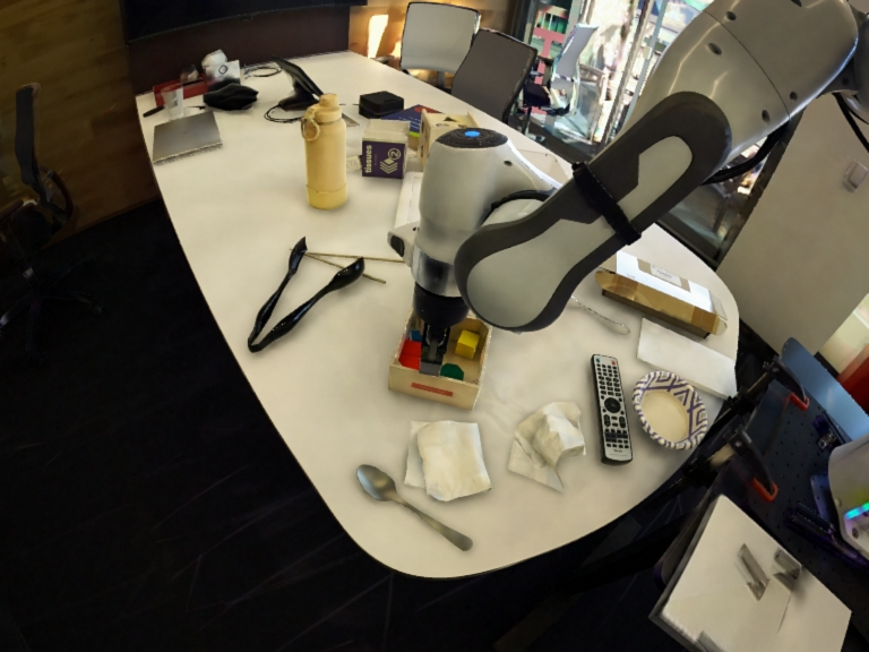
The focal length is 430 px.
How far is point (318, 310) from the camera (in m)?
0.732
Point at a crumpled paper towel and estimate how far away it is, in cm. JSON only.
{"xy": [535, 460], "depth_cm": 58.6}
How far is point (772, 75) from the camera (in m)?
0.192
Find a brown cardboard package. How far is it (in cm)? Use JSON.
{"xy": [621, 274], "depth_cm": 80.3}
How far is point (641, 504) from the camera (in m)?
1.302
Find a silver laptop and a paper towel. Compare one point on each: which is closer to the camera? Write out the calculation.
Silver laptop: at (171, 139), depth ≈ 112.8 cm
Paper towel: at (431, 460), depth ≈ 55.3 cm
Compare the depths: 55.3 < 112.8
Closer to the camera: paper towel
